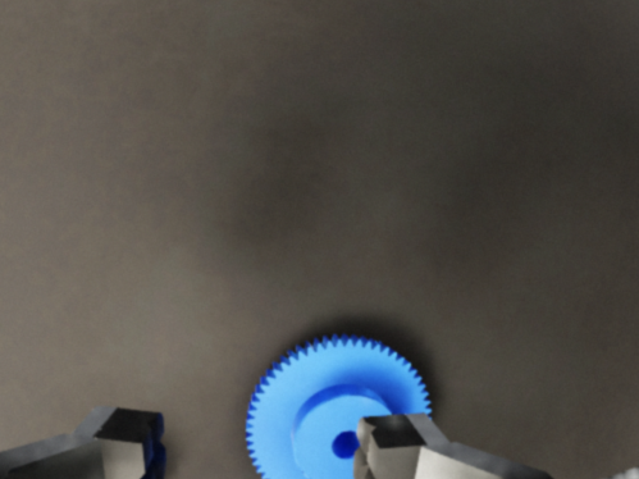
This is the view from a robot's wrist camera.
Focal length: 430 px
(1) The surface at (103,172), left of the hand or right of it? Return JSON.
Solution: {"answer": "left"}
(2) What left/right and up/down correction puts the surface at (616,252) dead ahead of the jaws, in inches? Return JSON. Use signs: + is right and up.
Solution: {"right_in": 6.0, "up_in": 1.5}
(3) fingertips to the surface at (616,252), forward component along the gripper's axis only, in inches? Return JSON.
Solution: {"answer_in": 2.1}
